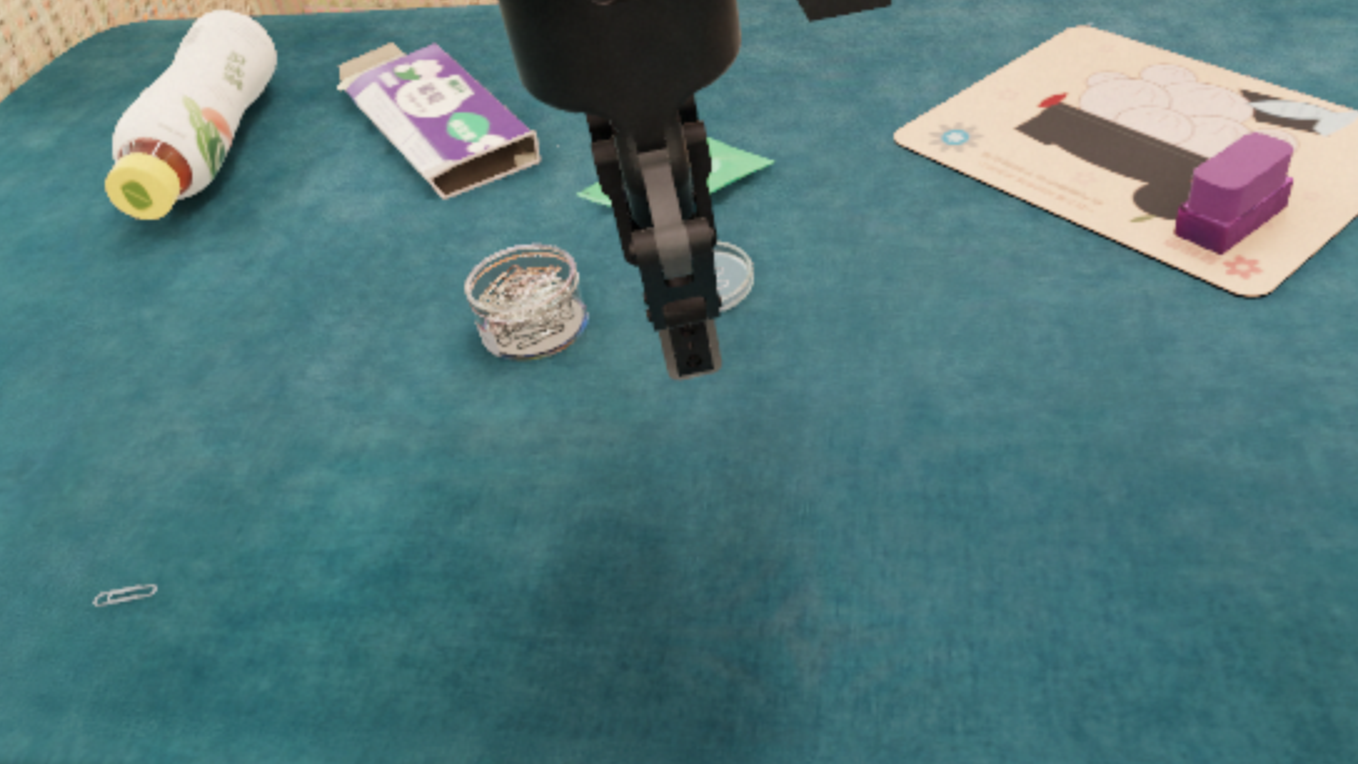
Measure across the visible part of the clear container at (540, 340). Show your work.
True size ~ 5.8 cm
Edge pixels: (474, 320), (578, 285)
Apparent size = sqrt((578 - 474)**2 + (320 - 285)**2) = 110 px
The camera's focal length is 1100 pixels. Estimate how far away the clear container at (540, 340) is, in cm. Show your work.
Distance from the camera = focal length * true size / apparent size = 1100 * 5.8 / 110 = 58.0 cm
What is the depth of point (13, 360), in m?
0.64
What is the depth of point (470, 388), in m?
0.58
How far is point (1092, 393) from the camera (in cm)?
52.6
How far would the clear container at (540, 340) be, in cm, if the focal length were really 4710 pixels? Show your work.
Distance from the camera = focal length * true size / apparent size = 4710 * 5.8 / 110 = 248.3 cm
